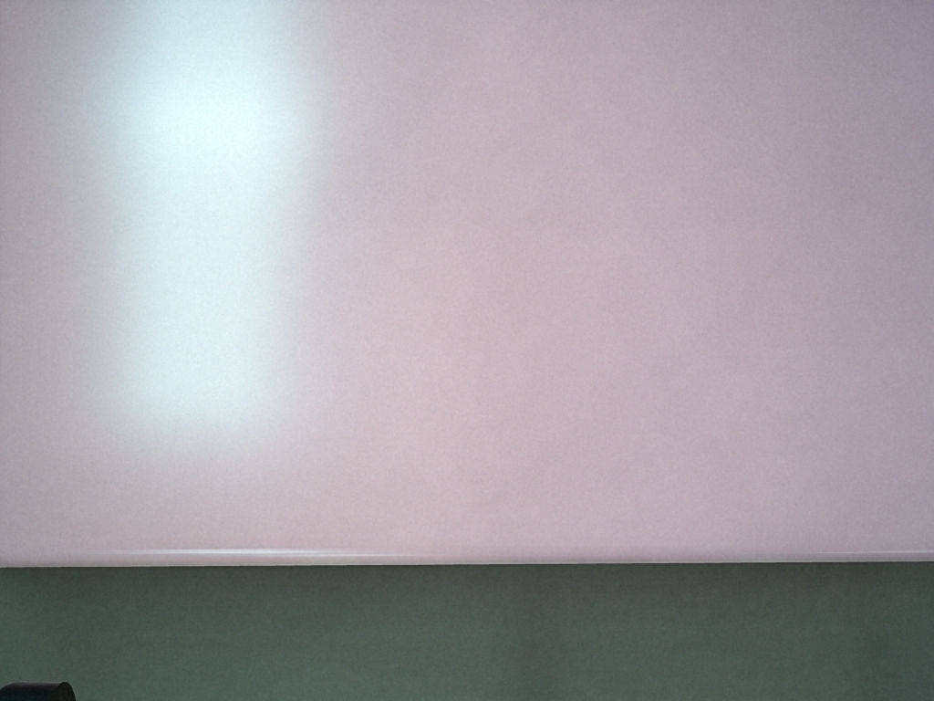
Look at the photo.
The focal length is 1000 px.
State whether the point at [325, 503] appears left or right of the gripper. Left.
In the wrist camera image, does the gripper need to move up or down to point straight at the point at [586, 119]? Up.
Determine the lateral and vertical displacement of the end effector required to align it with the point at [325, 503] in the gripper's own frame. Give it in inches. Left 1.3 in, down 1.5 in.
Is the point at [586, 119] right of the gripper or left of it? Right.
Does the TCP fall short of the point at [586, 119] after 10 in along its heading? No.
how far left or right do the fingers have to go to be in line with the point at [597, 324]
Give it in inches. Right 0.9 in.
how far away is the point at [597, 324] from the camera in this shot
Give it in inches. About 8.0 in.
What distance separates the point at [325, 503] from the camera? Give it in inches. About 7.9 in.
